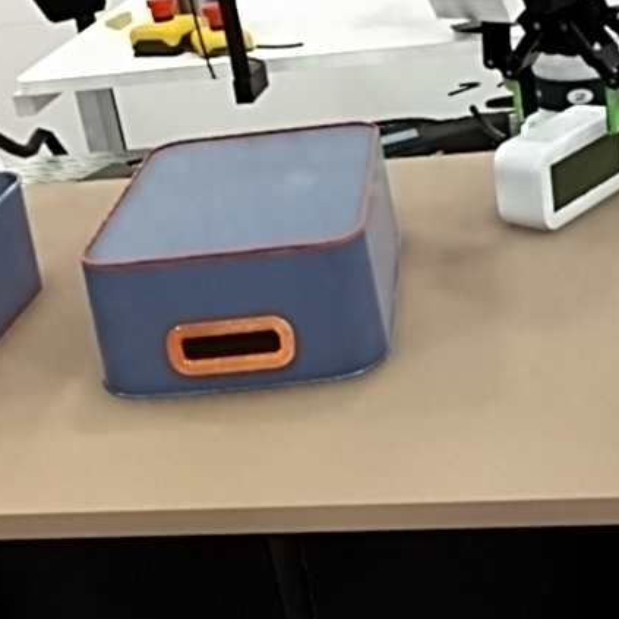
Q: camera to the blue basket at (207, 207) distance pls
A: 88.7 centimeters.
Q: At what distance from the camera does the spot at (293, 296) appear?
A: 79.9 centimeters.
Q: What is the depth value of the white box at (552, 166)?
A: 97.5 centimeters.
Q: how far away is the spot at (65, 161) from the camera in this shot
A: 189.5 centimeters.
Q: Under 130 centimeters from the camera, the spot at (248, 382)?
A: Yes.
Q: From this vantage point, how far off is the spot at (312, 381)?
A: 81.6 centimeters.
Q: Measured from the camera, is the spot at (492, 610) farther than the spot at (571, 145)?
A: Yes.
